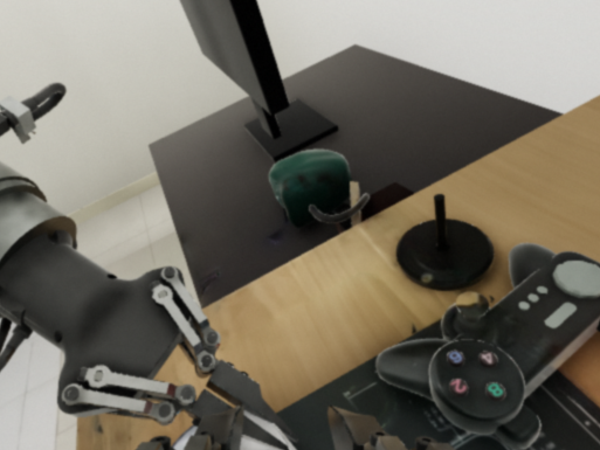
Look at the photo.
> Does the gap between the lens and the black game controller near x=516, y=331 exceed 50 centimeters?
nope
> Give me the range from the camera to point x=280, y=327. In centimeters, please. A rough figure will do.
36 centimeters
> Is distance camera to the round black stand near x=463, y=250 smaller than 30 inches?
yep
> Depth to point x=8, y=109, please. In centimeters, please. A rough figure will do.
21 centimeters
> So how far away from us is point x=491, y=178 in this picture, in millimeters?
428 millimeters
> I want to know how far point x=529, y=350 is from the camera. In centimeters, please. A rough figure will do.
25 centimeters
